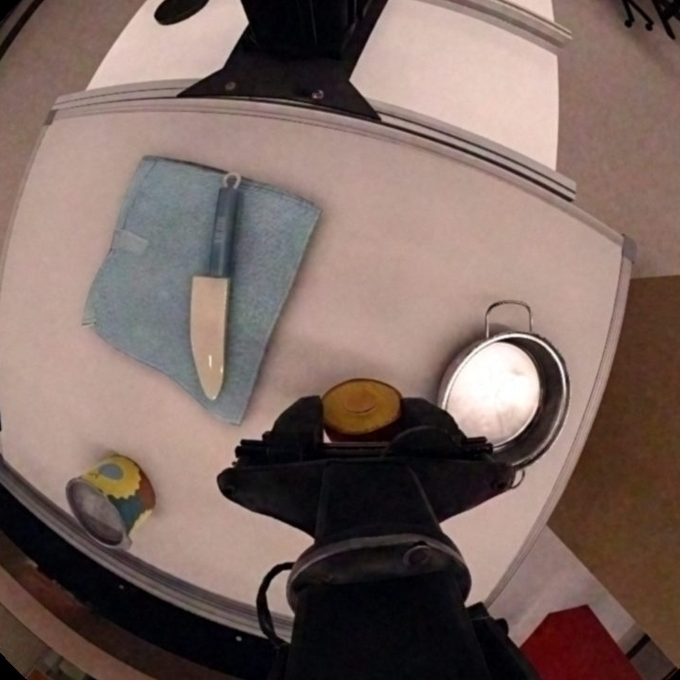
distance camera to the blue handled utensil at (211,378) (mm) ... 205
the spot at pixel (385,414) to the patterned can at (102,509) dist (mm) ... 236
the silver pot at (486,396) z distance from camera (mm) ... 210
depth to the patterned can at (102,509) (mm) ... 184
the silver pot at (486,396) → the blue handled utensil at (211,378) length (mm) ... 190
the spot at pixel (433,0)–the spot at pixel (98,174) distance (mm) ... 393
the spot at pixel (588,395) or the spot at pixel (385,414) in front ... spot at pixel (385,414)
